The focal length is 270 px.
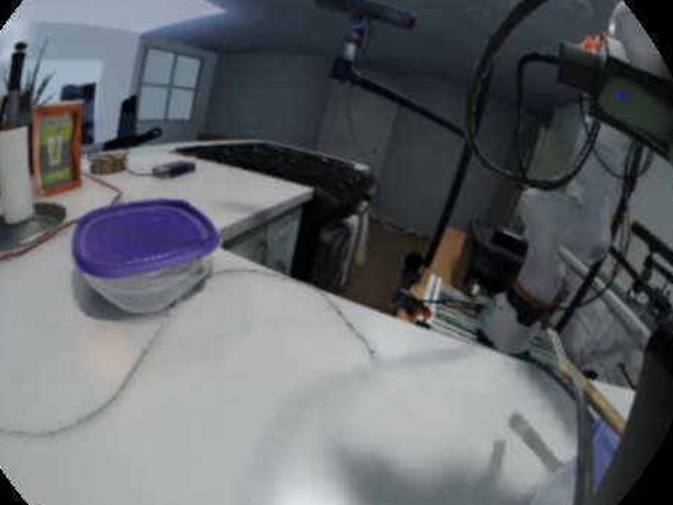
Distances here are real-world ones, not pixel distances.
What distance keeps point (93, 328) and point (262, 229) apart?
0.482m

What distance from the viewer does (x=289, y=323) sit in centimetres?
27.2

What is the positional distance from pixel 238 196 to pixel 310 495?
60.3 cm

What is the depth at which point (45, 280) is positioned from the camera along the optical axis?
0.609ft

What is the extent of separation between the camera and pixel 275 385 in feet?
0.655

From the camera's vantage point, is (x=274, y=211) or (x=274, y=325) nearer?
(x=274, y=325)

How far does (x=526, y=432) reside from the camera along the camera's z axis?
0.605 feet

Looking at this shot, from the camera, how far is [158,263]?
201 mm

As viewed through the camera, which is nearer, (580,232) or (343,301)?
(343,301)

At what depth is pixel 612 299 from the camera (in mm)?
719

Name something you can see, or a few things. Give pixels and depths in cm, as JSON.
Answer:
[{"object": "paper towel roll", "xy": [23, 202], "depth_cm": 21.8}, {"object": "clear plastic container", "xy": [120, 289], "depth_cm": 18.0}, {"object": "purple lid", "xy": [110, 251], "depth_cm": 19.8}, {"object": "paper towel holder", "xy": [35, 224], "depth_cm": 23.8}]

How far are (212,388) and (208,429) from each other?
0.122 feet

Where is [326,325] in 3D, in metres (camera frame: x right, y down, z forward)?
(-0.010, 0.079, 0.285)

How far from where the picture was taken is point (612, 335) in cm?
66.5

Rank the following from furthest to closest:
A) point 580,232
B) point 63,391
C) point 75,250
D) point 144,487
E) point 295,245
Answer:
1. point 295,245
2. point 580,232
3. point 75,250
4. point 63,391
5. point 144,487

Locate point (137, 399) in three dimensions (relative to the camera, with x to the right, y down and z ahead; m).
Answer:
(-0.148, 0.112, 0.141)

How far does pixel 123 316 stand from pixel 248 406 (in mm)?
157

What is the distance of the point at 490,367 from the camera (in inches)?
10.67
